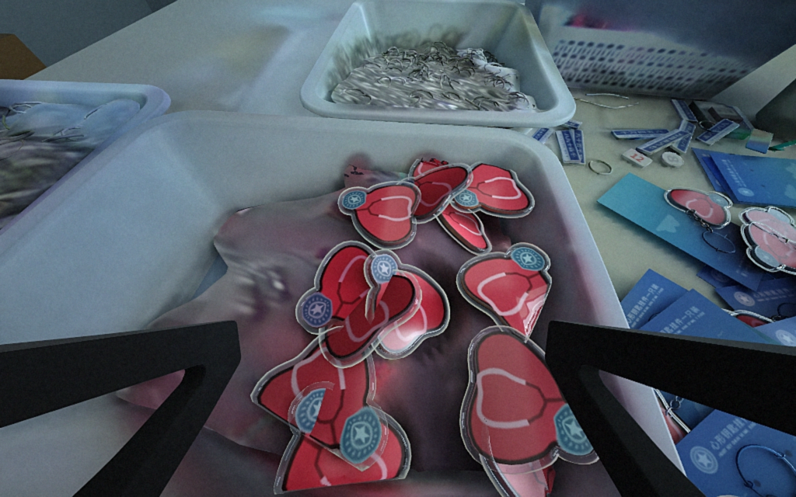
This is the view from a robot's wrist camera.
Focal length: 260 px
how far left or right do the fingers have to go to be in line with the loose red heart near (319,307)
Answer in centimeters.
Roughly 3.9 cm to the left for the loose red heart near (319,307).
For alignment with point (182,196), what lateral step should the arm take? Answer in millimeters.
That's 178 mm to the left.
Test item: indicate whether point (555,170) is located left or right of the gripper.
My answer: right.
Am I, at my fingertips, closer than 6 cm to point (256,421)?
No
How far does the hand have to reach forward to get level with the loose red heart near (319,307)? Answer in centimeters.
4.9 cm or so.
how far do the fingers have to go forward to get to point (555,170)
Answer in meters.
Something like 0.110 m.
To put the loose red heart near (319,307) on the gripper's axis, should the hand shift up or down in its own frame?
To aim directly at the loose red heart near (319,307), the end effector must shift, in its own frame, down.
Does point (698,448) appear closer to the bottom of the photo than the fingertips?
Yes.
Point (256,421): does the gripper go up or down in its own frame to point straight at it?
In the tool frame, the vertical direction toward point (256,421) is down.
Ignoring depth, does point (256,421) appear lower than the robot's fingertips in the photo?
Yes.
